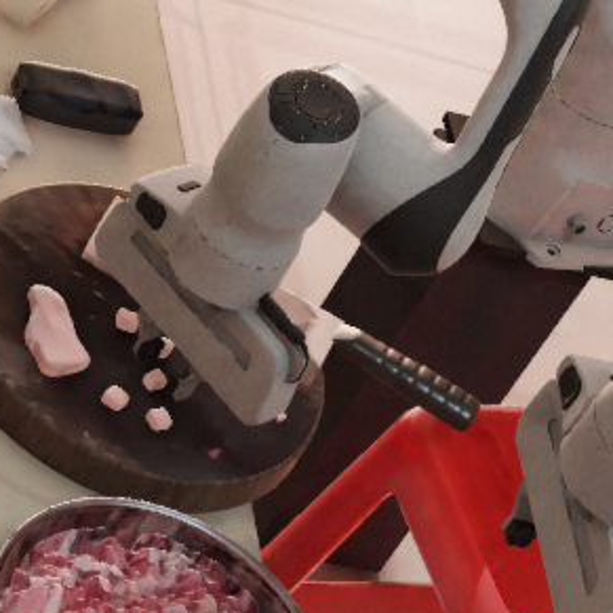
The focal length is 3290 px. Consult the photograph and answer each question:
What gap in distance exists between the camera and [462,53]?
3.957 m

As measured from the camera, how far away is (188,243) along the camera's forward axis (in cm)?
243.0

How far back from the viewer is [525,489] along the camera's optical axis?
2177mm

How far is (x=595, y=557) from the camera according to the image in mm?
2064

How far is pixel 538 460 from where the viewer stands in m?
2.155

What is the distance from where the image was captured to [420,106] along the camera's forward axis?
3845 millimetres

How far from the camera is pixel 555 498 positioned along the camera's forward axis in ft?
6.971

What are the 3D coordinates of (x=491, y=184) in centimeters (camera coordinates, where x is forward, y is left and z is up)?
(244.1, -13.7, 9.0)

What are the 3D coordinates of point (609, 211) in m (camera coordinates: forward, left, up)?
(2.952, -0.271, 0.085)

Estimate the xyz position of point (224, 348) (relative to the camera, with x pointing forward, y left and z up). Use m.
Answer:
(2.469, 0.062, -0.032)

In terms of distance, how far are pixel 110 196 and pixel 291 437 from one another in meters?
0.264

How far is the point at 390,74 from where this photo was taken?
3.863 m

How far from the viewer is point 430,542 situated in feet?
8.765

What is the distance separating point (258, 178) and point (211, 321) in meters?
0.154

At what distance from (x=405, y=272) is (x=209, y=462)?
21.8cm
